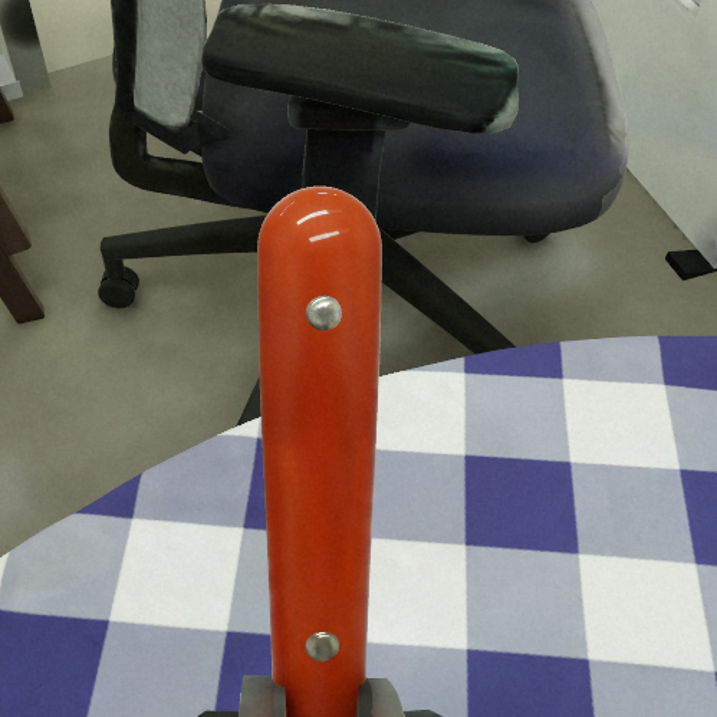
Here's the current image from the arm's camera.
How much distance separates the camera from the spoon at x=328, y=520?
13.9 centimetres.
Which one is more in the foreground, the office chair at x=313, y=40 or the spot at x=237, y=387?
The office chair at x=313, y=40.
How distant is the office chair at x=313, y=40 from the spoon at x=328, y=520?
61.0 centimetres.
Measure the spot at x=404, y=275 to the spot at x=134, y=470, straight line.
43.5 centimetres.
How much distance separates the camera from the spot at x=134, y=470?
124.4 centimetres.
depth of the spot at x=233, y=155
92.8 centimetres.
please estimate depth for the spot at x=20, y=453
125.3 centimetres.
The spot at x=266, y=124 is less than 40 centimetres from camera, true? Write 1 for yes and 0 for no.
0
